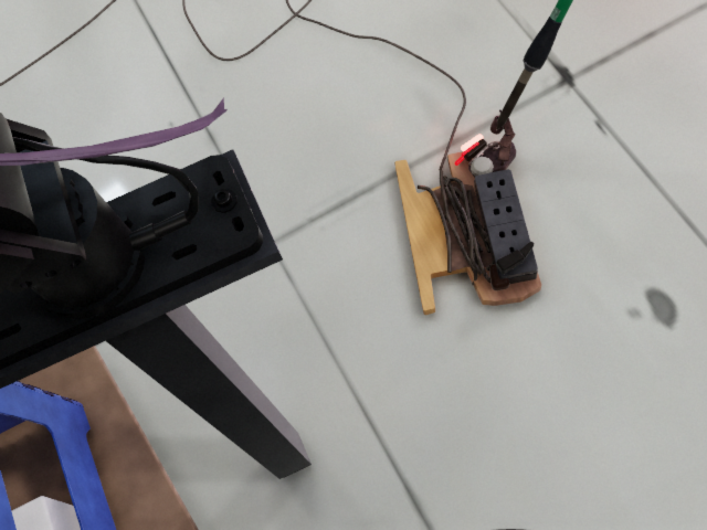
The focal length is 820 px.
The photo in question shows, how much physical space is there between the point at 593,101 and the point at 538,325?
0.35 metres

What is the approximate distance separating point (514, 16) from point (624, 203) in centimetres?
35.4

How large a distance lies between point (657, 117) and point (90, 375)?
83.7cm

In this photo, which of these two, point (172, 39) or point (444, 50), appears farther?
point (172, 39)

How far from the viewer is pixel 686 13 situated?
3.940 feet

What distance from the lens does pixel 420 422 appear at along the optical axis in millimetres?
1008

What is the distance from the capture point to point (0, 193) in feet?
1.19

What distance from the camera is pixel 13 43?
4.468 ft

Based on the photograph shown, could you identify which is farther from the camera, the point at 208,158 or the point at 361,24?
the point at 361,24

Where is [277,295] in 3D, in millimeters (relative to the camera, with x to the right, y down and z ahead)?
(-103, 41, 1106)

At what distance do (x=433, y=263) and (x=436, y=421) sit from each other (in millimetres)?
207

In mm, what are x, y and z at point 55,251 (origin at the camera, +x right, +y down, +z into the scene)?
(-141, -7, 388)

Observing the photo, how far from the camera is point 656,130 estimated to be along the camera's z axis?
112.8cm

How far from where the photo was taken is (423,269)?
107.2cm

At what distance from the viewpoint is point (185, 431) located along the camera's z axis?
104.5 cm

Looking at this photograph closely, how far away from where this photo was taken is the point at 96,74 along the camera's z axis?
130.9 cm

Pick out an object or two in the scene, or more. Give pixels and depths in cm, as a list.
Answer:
- soldering iron (541, 46): 99.6 cm

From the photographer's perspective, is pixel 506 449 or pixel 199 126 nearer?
pixel 199 126
